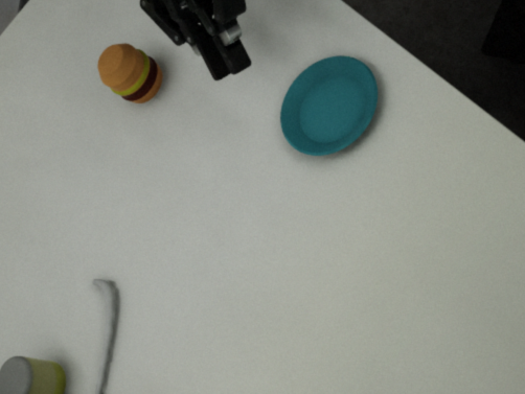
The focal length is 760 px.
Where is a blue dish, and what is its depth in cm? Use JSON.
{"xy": [323, 128], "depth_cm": 67.8}
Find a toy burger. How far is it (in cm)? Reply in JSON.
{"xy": [127, 75], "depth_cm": 77.3}
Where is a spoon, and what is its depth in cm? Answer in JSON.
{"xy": [107, 339], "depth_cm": 72.7}
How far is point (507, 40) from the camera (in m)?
1.411
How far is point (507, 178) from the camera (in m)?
0.576
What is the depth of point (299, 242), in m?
0.656
